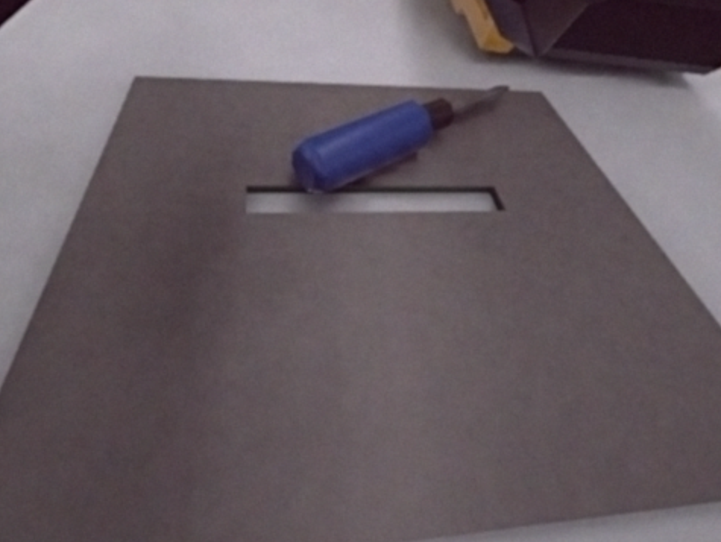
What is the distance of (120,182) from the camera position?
0.13m

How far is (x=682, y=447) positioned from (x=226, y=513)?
0.13m

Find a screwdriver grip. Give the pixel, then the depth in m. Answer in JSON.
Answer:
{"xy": [348, 160], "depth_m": 0.132}

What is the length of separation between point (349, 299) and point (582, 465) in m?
0.08

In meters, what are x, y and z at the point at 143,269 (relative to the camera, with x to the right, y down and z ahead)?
(-0.074, -0.002, 0.115)

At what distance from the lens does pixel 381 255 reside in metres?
0.14

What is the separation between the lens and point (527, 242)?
151 millimetres

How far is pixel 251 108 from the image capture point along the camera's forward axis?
16.3 cm

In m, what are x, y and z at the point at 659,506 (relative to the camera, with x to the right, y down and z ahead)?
(0.076, 0.058, 0.113)

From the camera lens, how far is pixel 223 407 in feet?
0.33

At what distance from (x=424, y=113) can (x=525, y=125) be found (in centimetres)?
7.6

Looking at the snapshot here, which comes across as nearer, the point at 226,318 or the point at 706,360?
the point at 226,318

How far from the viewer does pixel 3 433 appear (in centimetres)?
8.9

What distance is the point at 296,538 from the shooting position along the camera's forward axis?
93mm

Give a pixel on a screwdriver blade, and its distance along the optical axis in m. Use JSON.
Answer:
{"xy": [440, 111], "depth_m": 0.159}

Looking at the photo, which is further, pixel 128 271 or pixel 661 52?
pixel 661 52

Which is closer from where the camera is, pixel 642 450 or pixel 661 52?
pixel 642 450

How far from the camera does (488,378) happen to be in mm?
120

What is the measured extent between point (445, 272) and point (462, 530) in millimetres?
72
